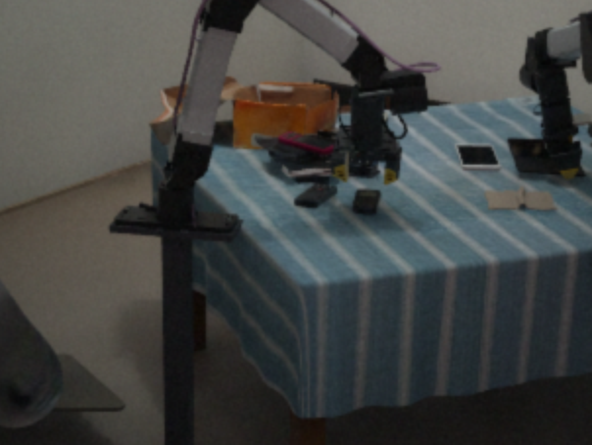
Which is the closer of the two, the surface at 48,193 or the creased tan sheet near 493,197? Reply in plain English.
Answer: That would be the creased tan sheet near 493,197.
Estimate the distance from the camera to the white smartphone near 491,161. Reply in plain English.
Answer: 8.8 ft, roughly.
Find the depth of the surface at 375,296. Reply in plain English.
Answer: Depth: 7.1 ft.
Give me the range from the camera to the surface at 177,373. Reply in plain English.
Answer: I'd say 7.9 ft.
